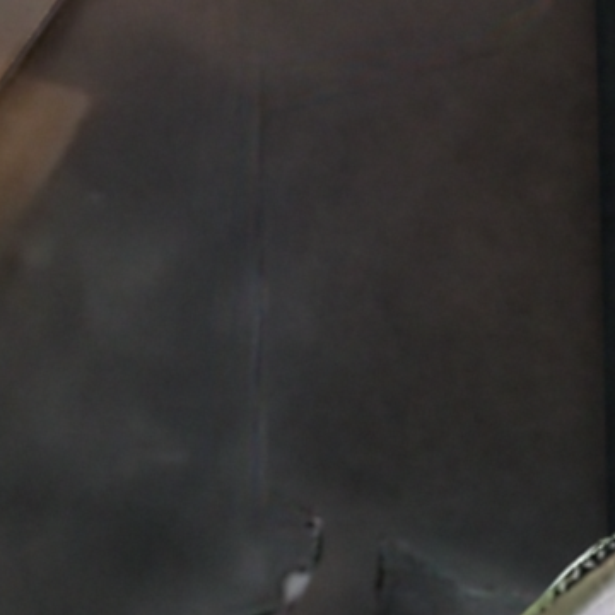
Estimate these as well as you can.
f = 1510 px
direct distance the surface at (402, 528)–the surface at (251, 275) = 7.0 cm
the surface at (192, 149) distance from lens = 37.0 cm
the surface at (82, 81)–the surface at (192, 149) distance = 3.5 cm
